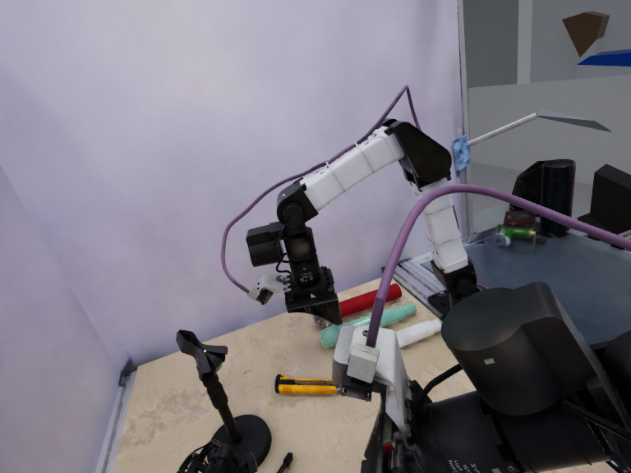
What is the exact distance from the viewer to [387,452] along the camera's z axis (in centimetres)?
24.6

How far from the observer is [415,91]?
35.52 inches

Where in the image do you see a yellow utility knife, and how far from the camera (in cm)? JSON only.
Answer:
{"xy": [308, 388], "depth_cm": 67.5}

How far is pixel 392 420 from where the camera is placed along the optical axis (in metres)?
0.259

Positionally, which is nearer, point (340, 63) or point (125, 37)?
point (125, 37)

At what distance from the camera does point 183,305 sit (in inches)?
34.22

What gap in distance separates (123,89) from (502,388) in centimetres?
78.3

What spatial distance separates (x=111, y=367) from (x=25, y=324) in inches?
11.54

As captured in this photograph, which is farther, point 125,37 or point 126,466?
point 125,37

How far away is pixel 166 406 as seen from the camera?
72.9cm

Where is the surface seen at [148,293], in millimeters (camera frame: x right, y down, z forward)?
(-397, 136, 830)

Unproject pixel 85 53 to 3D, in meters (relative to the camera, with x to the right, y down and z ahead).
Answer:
(-0.428, -0.340, 0.650)

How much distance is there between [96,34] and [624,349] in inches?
33.90

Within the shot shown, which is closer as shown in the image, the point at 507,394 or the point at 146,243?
the point at 507,394

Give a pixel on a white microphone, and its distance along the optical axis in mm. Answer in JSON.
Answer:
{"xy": [433, 325], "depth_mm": 745}

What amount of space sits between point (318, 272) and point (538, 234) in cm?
74.0

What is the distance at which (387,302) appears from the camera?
89.3 centimetres

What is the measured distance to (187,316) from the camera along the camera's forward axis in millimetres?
882

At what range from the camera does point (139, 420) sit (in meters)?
0.708
